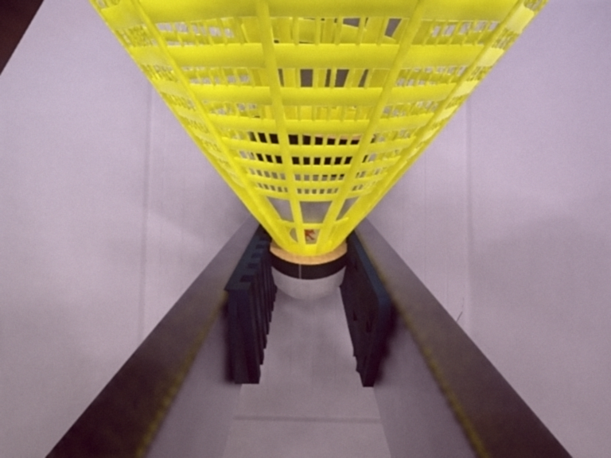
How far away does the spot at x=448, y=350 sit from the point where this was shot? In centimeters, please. I'd estimate 2.5 centimeters.
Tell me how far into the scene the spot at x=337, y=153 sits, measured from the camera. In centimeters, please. It's 2.5 centimeters away.
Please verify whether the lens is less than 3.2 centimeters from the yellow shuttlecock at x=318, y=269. no
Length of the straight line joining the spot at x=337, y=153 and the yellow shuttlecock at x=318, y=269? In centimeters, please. Just about 3.4 centimeters.
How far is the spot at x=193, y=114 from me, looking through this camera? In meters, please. Around 0.026 meters.
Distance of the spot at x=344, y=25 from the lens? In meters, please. That's 0.026 meters.
